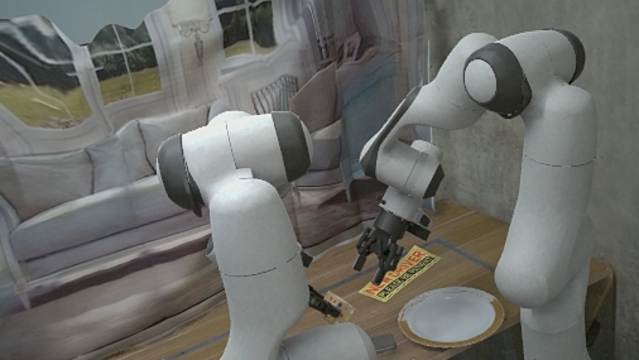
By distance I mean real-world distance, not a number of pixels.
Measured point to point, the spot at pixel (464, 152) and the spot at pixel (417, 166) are 86 cm apart.
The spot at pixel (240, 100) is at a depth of 174 cm.
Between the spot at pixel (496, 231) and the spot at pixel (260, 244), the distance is 132 cm.
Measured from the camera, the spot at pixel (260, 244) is 77 cm away.
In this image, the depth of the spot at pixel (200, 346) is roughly 165 cm.
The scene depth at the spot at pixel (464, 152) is 208 cm.
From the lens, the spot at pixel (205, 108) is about 173 cm away.
